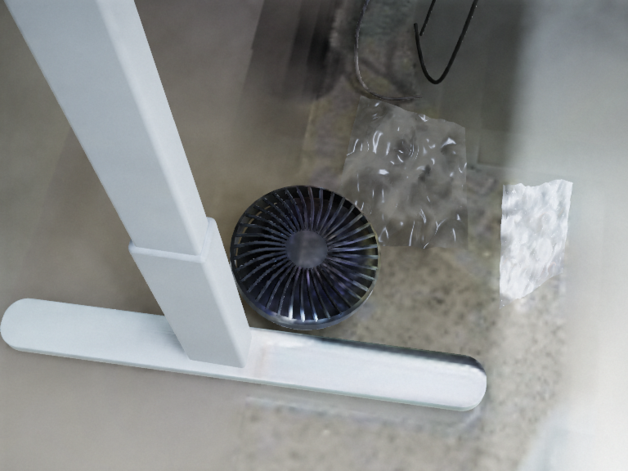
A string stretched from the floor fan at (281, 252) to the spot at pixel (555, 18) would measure 2 feet.
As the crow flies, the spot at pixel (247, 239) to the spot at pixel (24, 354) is 1 foot.
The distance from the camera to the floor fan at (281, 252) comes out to 4 feet.
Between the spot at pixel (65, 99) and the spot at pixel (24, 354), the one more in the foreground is the spot at pixel (65, 99).
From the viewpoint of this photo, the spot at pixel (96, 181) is 4 feet away.
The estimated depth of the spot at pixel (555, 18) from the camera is 5 feet.
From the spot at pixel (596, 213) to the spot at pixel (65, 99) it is 3 feet.
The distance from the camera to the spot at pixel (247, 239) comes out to 4 feet.
